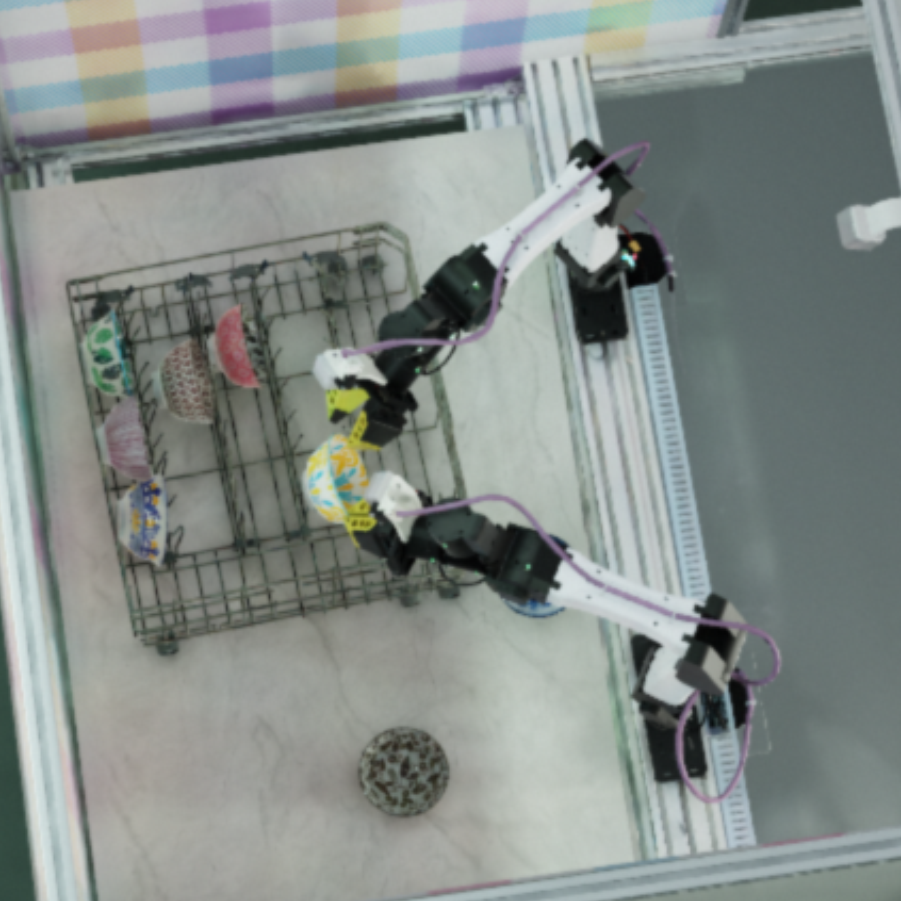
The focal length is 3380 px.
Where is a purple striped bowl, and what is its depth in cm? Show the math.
Position in the image: (130, 450)
Endpoints: (114, 407), (128, 477)
Size in pixels = sqrt((128 - 114)^2 + (477 - 407)^2) = 71 px
Actual size: about 9.4 cm
Depth = focal length * actual size / size in pixels = 3380 * 9.4 / 71 = 447.5 cm
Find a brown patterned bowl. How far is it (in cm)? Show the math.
Position in the image: (186, 375)
Endpoints: (172, 349), (190, 421)
Size in pixels = sqrt((190 - 172)^2 + (421 - 349)^2) = 74 px
Actual size: about 9.8 cm
Depth = focal length * actual size / size in pixels = 3380 * 9.8 / 74 = 447.6 cm
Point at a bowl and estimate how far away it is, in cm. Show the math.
Position in the image: (243, 358)
Endpoints: (226, 311), (241, 385)
Size in pixels = sqrt((241 - 226)^2 + (385 - 311)^2) = 76 px
Actual size: about 10.0 cm
Depth = focal length * actual size / size in pixels = 3380 * 10.0 / 76 = 444.7 cm
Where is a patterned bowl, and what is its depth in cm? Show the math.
Position in the image: (397, 780)
Endpoints: (372, 740), (436, 803)
Size in pixels = sqrt((436 - 372)^2 + (803 - 740)^2) = 90 px
Actual size: about 11.7 cm
Depth = focal length * actual size / size in pixels = 3380 * 11.7 / 90 = 439.4 cm
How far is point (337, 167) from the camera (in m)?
4.680
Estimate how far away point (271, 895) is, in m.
4.386
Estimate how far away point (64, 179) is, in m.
4.691
